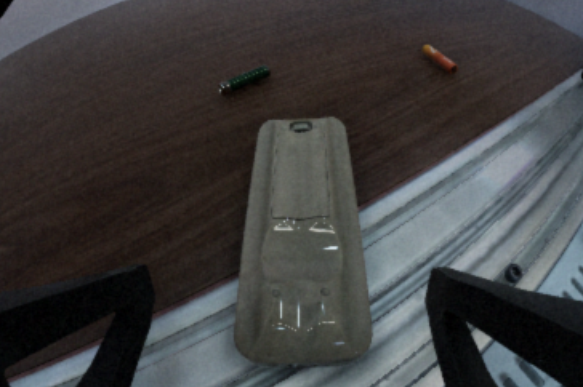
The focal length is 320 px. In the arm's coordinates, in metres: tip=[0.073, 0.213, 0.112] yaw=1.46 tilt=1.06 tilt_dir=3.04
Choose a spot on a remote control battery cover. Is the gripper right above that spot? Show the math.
Remote control battery cover: pixel (311, 194)
Where the gripper would land: (289, 309)
Offset right in the picture ≈ 0.008 m
Offset up in the picture ≈ 0.050 m
Picture right, in the arm's axes = (cos(yaw), sin(yaw)) = (cos(1.46), sin(1.46)) = (0.111, 0.994)
Picture up, in the arm's axes = (-sin(yaw), cos(yaw)) = (-0.994, 0.111)
Move = offset right * picture right + offset up * picture up = 0.008 * (0.111, 0.994) + 0.050 * (-0.994, 0.111) = (-0.049, 0.014) m
Goal = tip + move = (0.073, 0.213) + (-0.049, 0.014) = (0.024, 0.227) m
Length of the move = sqrt((-0.049)^2 + 0.014^2) = 0.051 m
Lined up (within 0.02 m)? 0.051 >= 0.02, so no
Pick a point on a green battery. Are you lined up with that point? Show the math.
Green battery: pixel (233, 87)
Where the gripper would land: (289, 309)
Offset right in the picture ≈ -0.050 m
Offset up in the picture ≈ 0.171 m
Picture right, in the arm's axes = (cos(yaw), sin(yaw)) = (cos(1.46), sin(1.46)) = (0.111, 0.994)
Picture up, in the arm's axes = (-sin(yaw), cos(yaw)) = (-0.994, 0.111)
Move = offset right * picture right + offset up * picture up = -0.050 * (0.111, 0.994) + 0.171 * (-0.994, 0.111) = (-0.176, -0.031) m
Goal = tip + move = (0.073, 0.213) + (-0.176, -0.031) = (-0.103, 0.182) m
Length of the move = sqrt((-0.176)^2 + (-0.031)^2) = 0.179 m
Lined up (within 0.02 m)? 0.179 >= 0.02, so no
